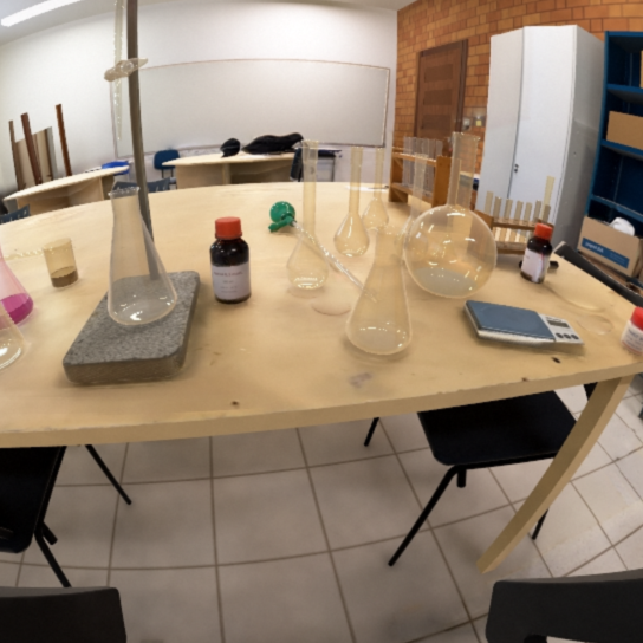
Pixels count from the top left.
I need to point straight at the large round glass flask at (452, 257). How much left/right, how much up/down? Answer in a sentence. I'd say 7 in right and 9 in up.
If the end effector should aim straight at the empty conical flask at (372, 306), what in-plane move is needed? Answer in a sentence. It needs 3 in right and 5 in up.
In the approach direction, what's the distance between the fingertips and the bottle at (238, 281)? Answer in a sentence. That'd be 13 in.
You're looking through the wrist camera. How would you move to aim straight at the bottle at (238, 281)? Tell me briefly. 2 in left and 7 in up, roughly.
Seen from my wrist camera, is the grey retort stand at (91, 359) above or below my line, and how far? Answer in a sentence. Shift 3 in up to line up.
